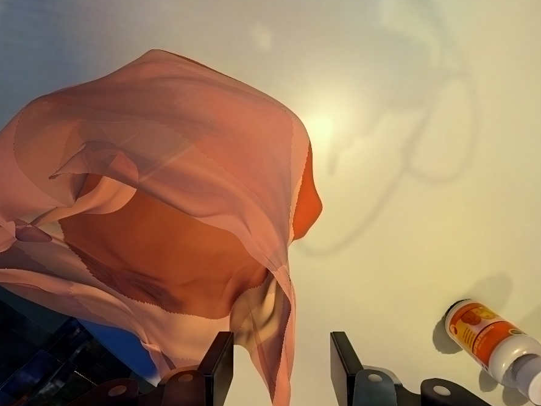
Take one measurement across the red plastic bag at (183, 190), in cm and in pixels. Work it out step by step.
True span ≈ 22.4 cm
Edge pixels: (117, 327), (237, 79)
Span in pixels = √((237 - 117)² + (327 - 79)²) = 276 px
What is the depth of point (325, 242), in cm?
28.6
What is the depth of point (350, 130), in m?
0.268
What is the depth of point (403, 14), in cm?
25.4
